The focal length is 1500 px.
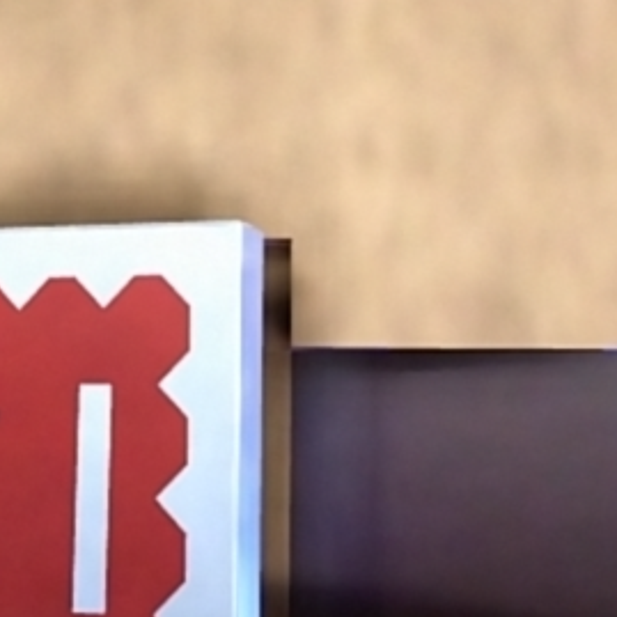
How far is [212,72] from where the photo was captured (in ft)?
0.267

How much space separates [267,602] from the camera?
8.4cm

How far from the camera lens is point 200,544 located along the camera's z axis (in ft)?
0.232

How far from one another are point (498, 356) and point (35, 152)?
0.028m

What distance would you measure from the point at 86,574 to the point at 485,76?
3.3cm

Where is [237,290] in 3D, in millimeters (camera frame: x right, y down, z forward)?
(-3, -1, 71)

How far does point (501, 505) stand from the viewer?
83 mm

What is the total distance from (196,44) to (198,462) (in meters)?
0.024

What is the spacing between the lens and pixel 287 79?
0.267 feet

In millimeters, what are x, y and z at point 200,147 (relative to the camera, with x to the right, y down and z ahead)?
(-6, -9, 81)

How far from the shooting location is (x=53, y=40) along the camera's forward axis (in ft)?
0.267

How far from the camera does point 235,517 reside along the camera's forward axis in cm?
7.0

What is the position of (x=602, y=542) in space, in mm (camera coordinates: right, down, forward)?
(16, 12, 81)

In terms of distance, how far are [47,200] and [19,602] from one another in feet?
0.069

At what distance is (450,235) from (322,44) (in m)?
0.013

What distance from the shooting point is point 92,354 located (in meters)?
0.073

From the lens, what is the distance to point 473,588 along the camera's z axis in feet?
0.272
